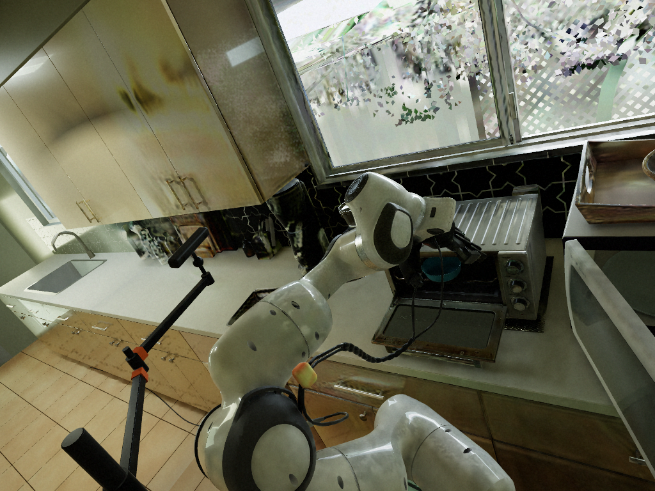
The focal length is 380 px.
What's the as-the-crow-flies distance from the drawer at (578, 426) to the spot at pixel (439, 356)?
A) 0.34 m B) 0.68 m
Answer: A
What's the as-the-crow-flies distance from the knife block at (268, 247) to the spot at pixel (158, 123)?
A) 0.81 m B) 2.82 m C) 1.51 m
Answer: A
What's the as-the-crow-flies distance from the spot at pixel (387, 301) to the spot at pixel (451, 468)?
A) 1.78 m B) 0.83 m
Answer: B
